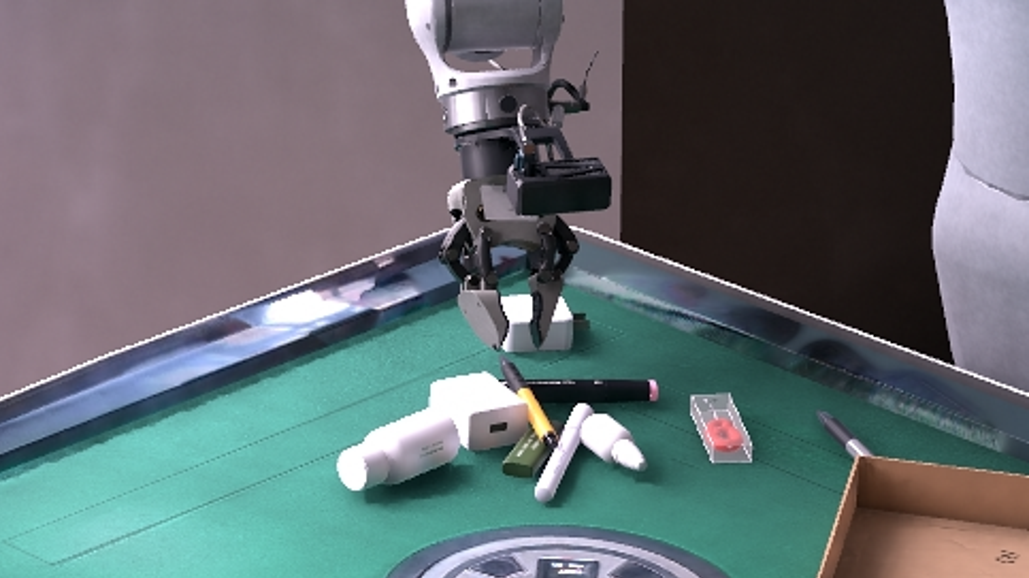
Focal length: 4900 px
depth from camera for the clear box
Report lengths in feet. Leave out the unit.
11.2
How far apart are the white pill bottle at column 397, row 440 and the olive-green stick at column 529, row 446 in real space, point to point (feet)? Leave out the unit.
0.4
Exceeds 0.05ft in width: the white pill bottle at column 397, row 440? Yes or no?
yes
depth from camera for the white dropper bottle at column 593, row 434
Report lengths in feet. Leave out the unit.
11.2
